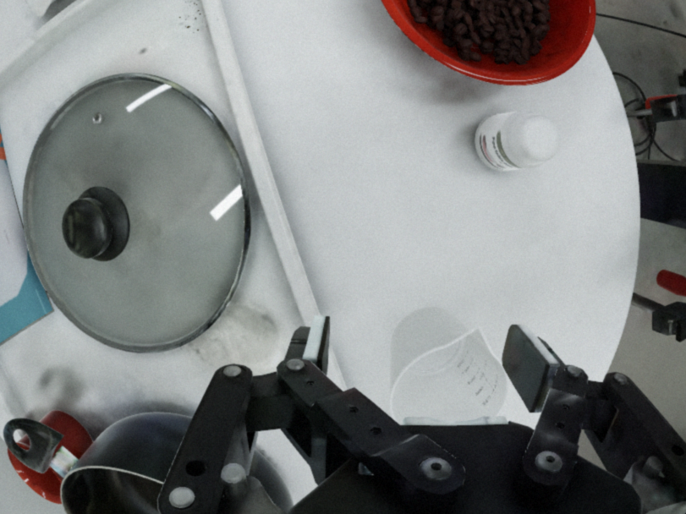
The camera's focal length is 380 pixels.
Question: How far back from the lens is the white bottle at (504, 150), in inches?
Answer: 8.9

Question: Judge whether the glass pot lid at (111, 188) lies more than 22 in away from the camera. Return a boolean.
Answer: False

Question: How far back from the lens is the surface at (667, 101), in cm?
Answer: 22.1

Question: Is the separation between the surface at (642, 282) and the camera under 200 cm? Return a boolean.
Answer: True

